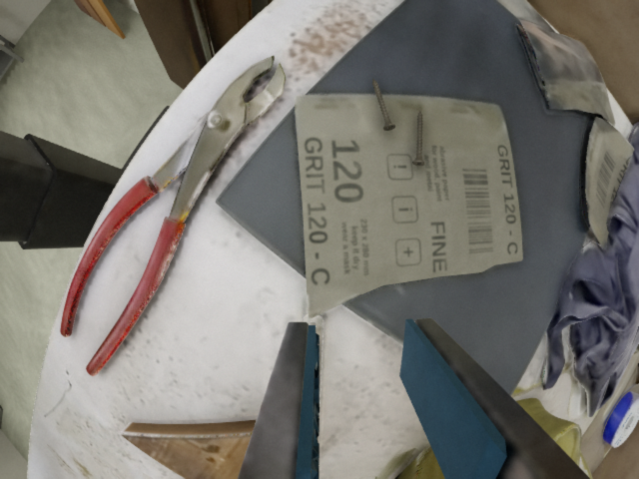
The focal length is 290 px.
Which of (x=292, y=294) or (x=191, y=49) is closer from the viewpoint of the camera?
(x=292, y=294)

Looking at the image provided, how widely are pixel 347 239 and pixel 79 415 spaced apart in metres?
0.273

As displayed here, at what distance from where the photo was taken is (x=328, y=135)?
0.542ft

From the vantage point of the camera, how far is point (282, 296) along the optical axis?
0.170 m

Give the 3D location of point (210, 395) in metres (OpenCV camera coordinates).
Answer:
(-0.073, 0.104, 0.168)

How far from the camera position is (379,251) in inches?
6.57

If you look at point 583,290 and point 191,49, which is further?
point 191,49

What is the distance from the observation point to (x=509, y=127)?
17.4 centimetres

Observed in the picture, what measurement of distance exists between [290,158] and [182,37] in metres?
0.860

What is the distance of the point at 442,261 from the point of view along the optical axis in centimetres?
16.9

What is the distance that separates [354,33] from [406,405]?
0.262 m

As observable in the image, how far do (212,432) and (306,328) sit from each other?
14.5 centimetres

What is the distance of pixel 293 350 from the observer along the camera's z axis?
64mm

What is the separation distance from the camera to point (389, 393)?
0.173 metres

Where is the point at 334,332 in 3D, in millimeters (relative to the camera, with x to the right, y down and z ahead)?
(9, 56, 171)

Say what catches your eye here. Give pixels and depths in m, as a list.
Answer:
- worn sandpaper (563,62): 0.160 m
- loose screw (418,152): 0.163 m
- red handled pliers (226,125): 0.160 m

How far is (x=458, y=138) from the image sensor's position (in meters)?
0.170

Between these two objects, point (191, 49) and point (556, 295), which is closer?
point (556, 295)
